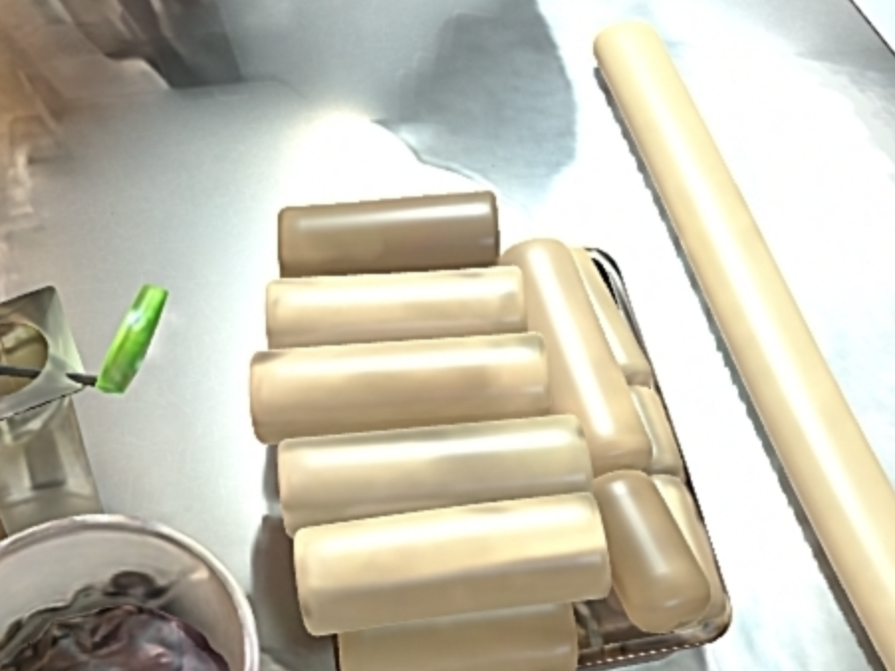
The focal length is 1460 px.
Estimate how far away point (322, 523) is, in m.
0.772
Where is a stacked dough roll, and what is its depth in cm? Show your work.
Position in the image: (431, 572)
Opposite edges: (295, 583), (607, 542)
Apparent size = sqrt((607 - 295)**2 + (583 - 542)**2) = 315 px
Actual size ~ 15.9 cm
Depth = focal length * actual size / apparent size = 1460 * 15.9 / 315 = 73.7 cm
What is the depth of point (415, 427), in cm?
82.0
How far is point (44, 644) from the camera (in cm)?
80.7
